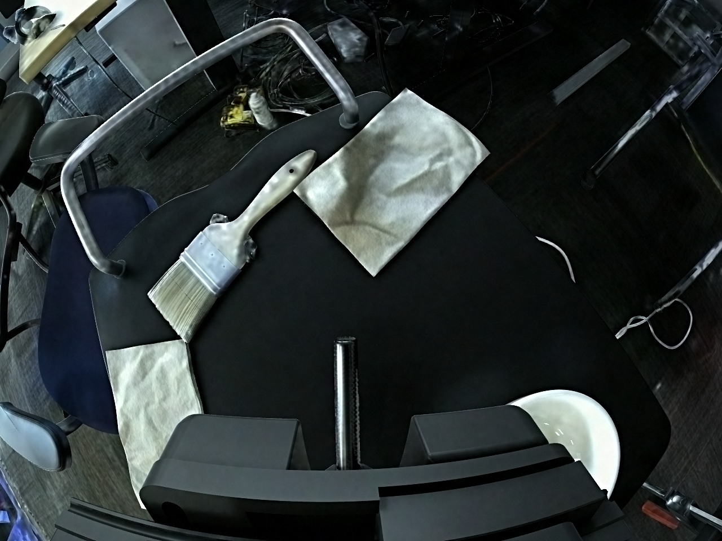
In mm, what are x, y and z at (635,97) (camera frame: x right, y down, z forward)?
(1245, -787, 1108)

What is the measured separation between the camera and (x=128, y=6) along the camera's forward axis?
0.80m

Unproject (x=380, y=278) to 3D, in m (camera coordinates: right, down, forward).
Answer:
(0.016, 0.006, 0.290)

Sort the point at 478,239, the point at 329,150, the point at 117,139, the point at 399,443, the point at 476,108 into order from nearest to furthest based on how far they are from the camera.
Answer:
1. the point at 399,443
2. the point at 478,239
3. the point at 329,150
4. the point at 476,108
5. the point at 117,139

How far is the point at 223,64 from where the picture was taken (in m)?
1.07

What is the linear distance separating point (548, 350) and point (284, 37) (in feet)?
4.98

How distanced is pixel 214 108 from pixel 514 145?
1123 millimetres

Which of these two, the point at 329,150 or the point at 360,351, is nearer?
the point at 360,351

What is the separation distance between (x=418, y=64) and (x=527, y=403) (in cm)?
130.2

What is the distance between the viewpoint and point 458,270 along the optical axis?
0.29 metres

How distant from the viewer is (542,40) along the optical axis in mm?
1190

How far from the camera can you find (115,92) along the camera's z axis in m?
1.28

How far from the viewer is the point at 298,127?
1.081ft

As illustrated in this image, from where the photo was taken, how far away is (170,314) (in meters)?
0.28

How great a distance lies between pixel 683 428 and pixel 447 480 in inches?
59.37

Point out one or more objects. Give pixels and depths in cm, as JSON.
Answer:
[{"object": "paint brush", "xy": [223, 242], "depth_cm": 29.4}, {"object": "dark rod", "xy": [350, 386], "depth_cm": 12.2}, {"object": "wrinkled paper", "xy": [419, 142], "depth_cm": 30.4}]

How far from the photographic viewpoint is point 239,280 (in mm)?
297

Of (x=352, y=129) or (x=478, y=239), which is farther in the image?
(x=352, y=129)
